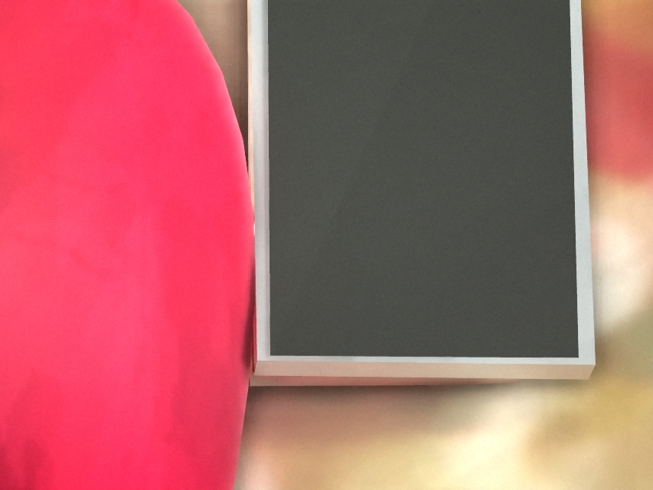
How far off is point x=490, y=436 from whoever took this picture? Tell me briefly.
59.8 centimetres from the camera.
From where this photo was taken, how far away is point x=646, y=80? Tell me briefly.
Its depth is about 62.9 centimetres.
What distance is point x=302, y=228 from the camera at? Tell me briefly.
That's 59.4 centimetres.
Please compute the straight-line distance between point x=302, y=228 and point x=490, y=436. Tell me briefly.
Somewhere around 5.5 centimetres.
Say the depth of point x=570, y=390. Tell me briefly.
About 60.2 centimetres from the camera.
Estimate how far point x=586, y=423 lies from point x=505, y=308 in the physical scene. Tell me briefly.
I get 2.9 centimetres.
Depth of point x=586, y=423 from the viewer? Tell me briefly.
Point x=586, y=423 sits about 59.9 centimetres away.
